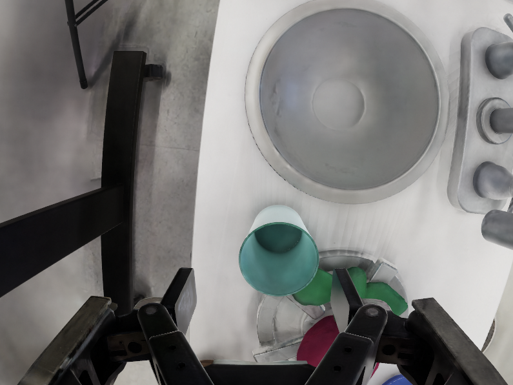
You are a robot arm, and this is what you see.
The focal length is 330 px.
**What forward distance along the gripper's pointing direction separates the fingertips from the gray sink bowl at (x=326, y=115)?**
15.6 cm

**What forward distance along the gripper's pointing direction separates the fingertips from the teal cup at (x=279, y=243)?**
8.4 cm

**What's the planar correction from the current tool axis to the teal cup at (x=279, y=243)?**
1.1 cm right / 1.6 cm down

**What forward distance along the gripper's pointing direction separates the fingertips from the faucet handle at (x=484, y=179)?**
5.9 cm

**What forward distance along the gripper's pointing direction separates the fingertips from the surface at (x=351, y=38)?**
13.6 cm

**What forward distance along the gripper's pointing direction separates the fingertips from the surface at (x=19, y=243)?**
13.1 cm

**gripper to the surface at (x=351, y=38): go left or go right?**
right

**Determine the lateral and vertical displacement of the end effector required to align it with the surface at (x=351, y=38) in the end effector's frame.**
7.6 cm right / 15.1 cm up

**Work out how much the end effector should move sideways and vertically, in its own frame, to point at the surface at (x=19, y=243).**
29.3 cm left / 5.2 cm down

